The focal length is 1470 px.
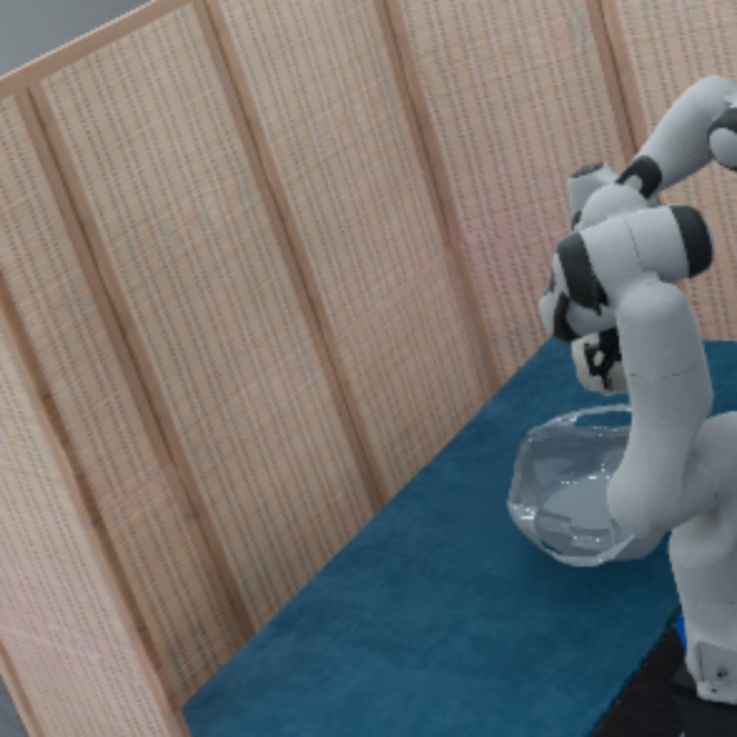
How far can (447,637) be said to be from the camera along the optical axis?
2.531 metres

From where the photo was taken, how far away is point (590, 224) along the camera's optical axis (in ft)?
6.912

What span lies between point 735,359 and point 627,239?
3.779 feet

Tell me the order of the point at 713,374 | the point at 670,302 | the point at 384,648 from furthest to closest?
the point at 713,374
the point at 384,648
the point at 670,302

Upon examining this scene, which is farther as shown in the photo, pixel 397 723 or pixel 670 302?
pixel 397 723

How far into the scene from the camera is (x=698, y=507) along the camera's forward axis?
2.076 metres

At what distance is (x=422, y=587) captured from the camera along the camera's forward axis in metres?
2.677

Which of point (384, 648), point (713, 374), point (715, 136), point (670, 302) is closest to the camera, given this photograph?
point (670, 302)

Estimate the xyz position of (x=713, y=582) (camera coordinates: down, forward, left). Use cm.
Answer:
(30.3, 214.0, -49.0)

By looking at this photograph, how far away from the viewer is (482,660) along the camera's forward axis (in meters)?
2.453

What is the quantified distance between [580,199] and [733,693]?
3.106 ft

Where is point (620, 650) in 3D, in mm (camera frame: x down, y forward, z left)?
(443, 2380, -397)

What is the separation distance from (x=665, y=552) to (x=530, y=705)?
0.408m

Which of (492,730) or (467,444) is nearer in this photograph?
(492,730)

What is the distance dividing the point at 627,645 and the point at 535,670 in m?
0.152

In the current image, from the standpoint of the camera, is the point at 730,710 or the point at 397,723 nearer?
the point at 730,710

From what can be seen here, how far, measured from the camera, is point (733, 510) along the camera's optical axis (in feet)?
6.928

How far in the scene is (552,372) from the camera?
10.631ft

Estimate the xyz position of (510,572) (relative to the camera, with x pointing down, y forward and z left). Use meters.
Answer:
(0.359, 2.642, -0.249)

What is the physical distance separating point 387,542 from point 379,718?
492mm

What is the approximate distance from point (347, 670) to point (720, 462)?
2.591 feet

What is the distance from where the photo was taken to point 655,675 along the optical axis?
336.8 centimetres

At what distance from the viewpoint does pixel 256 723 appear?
8.120ft
